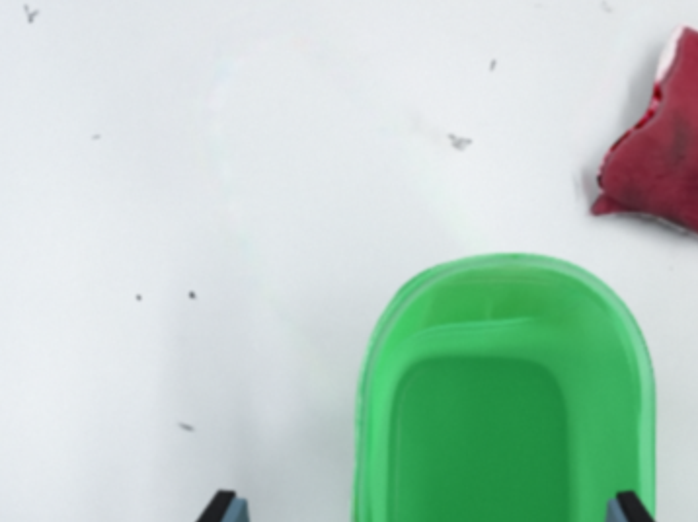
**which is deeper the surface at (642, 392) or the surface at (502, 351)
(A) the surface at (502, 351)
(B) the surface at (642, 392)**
A

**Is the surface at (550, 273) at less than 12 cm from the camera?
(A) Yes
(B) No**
B

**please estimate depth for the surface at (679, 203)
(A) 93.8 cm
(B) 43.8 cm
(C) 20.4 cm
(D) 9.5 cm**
B

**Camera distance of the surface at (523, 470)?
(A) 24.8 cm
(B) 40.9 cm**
B

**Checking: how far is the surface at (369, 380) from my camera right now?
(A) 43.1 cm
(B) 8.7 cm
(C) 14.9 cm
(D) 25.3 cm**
D

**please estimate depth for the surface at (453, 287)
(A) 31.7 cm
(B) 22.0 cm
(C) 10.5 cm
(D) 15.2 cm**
A

